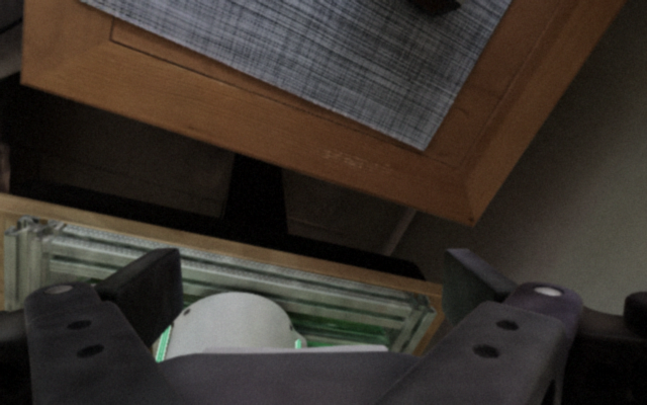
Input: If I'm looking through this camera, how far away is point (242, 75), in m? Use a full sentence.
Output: The estimated depth of point (242, 75) from the camera is 0.447 metres.
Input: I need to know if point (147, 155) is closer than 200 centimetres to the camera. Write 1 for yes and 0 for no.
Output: 1
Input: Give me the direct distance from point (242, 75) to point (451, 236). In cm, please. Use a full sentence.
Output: The real-world distance between point (242, 75) and point (451, 236) is approximately 82.4 centimetres.
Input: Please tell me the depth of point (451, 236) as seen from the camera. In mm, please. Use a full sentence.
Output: Along the camera's viewing axis, point (451, 236) is 1074 millimetres out.
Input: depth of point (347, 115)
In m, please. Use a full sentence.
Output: In camera coordinates, point (347, 115) has a depth of 0.486 metres.
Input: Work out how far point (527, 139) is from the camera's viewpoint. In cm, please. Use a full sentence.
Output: Point (527, 139) is at a depth of 54.2 centimetres.
